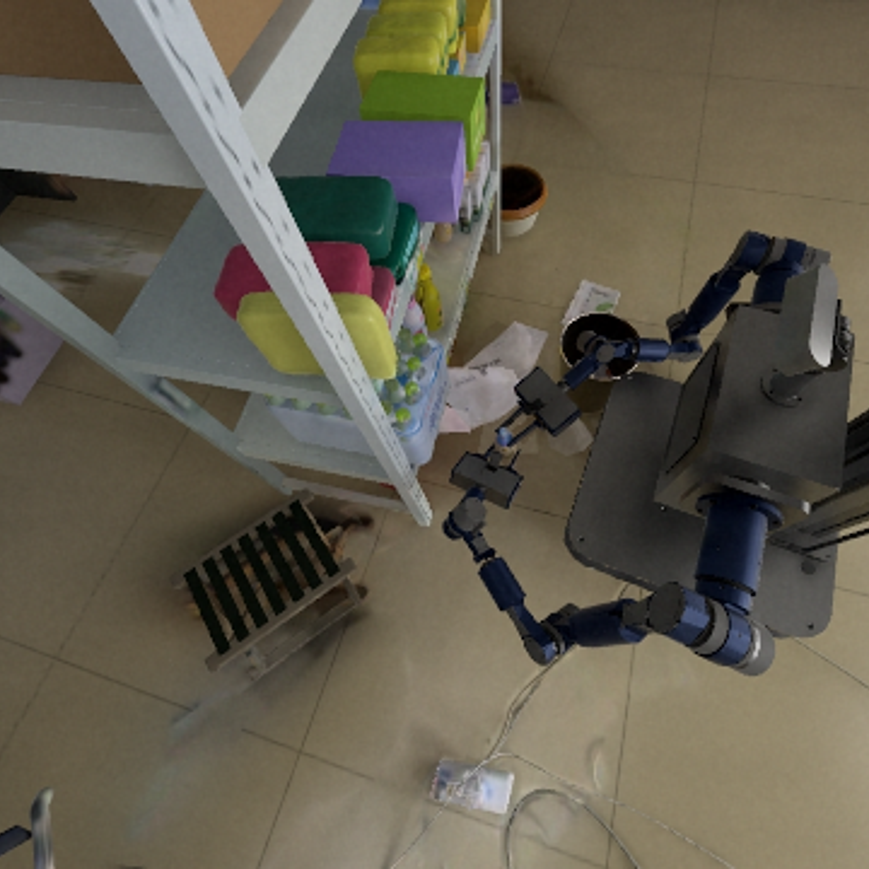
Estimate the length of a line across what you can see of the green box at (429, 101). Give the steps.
Actual size: about 24.2 cm
Endpoints: (374, 74), (484, 128)
Size in pixels = sqrt((484 - 374)^2 + (128 - 74)^2) = 123 px
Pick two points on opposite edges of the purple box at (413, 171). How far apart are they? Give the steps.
Actual size: about 25.0 cm
Endpoints: (328, 171), (465, 171)
Size in pixels = 465 - 328 = 137 px
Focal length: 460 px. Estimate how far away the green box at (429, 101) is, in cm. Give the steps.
Distance = focal length * actual size / size in pixels = 460 * 24.2 / 123 = 90.5 cm
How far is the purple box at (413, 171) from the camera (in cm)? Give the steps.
Distance = focal length * actual size / size in pixels = 460 * 25.0 / 137 = 83.9 cm
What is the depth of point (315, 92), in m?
1.11
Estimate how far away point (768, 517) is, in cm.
68.4
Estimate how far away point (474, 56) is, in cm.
113.0
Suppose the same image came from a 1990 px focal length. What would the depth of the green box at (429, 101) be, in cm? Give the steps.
Distance = focal length * actual size / size in pixels = 1990 * 24.2 / 123 = 391.5 cm
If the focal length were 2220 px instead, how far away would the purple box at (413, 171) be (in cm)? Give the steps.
Distance = focal length * actual size / size in pixels = 2220 * 25.0 / 137 = 405.1 cm
